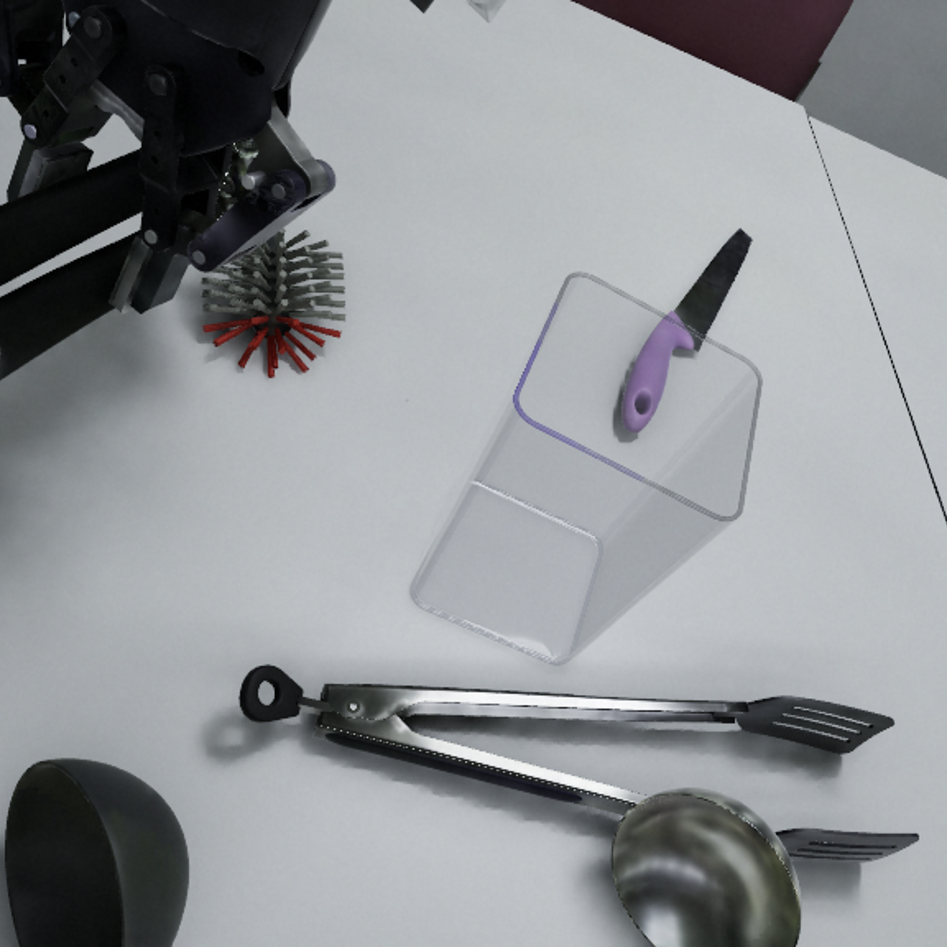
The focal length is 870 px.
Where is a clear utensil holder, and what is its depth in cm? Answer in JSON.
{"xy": [604, 426], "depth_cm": 46.5}
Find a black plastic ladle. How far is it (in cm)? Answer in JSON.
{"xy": [122, 865], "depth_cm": 26.1}
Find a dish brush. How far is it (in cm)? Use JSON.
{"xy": [272, 275], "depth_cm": 50.7}
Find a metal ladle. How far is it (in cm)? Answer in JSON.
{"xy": [727, 885], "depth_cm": 41.5}
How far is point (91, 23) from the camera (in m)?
0.276
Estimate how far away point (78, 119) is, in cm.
31.2
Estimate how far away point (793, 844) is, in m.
0.437
